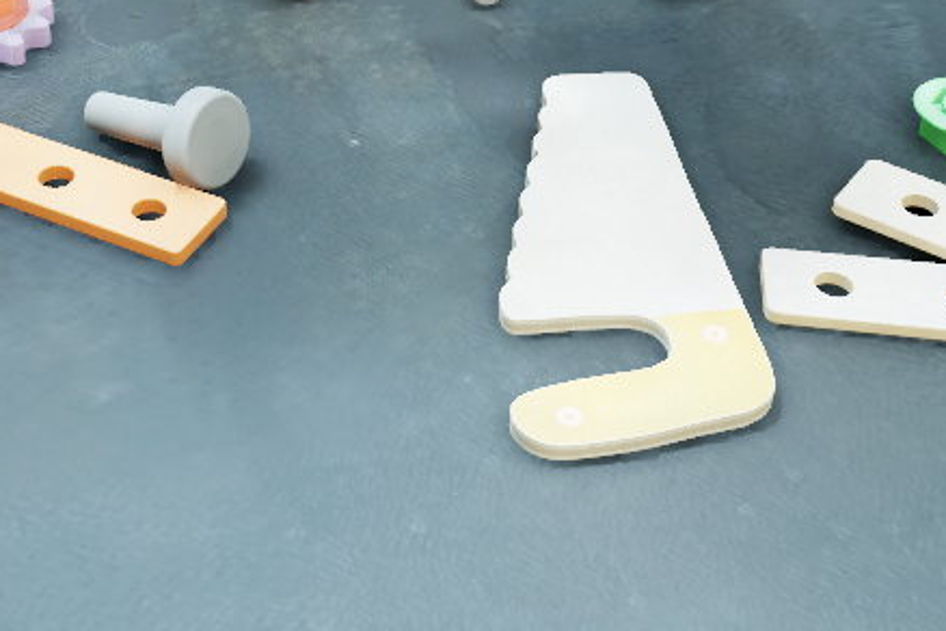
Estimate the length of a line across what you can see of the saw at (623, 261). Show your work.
True span ≈ 6.6 cm
Opposite edges: (508, 273), (721, 252)
Span in the image = sqrt((721 - 508)^2 + (273 - 252)^2) = 214 px
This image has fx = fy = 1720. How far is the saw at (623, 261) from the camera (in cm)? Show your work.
Distance = focal length * true span / span in the image = 1720 * 6.6 / 214 = 53.0 cm
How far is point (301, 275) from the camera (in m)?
0.526
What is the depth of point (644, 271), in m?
0.516
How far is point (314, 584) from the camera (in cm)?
43.0
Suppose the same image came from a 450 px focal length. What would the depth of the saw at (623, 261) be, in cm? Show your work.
Distance = focal length * true span / span in the image = 450 * 6.6 / 214 = 13.9 cm
